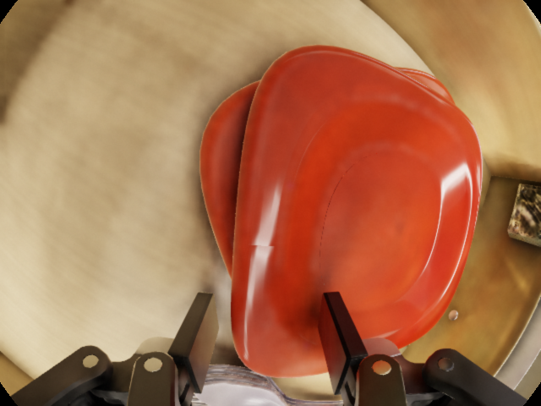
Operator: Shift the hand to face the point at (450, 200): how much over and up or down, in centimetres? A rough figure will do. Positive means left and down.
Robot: -11, -4
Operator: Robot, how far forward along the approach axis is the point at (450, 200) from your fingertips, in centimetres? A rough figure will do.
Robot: 2
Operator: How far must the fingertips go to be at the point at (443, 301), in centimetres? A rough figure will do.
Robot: 12
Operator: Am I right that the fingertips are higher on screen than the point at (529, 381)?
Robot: yes
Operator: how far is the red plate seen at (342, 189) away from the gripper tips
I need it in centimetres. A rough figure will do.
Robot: 6
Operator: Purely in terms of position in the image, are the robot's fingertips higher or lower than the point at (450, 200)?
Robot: lower
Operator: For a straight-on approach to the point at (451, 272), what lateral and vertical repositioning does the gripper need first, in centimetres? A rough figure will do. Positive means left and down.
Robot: -12, +0
